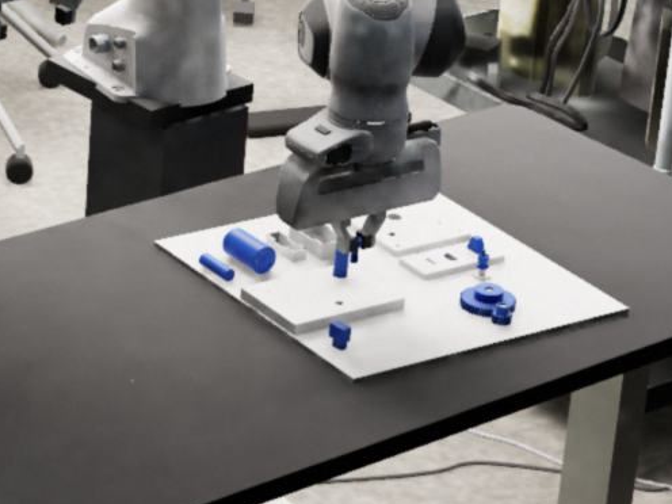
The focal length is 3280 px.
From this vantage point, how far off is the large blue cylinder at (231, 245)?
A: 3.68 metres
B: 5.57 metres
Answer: A
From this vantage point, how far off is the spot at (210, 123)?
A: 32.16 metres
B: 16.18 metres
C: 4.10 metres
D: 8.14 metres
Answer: C
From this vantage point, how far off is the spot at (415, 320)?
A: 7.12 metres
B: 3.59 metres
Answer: B
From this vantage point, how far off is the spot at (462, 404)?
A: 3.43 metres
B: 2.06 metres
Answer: A
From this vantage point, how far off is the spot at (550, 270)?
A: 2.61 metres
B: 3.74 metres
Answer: B
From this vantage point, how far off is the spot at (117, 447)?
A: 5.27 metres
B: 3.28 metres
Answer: B
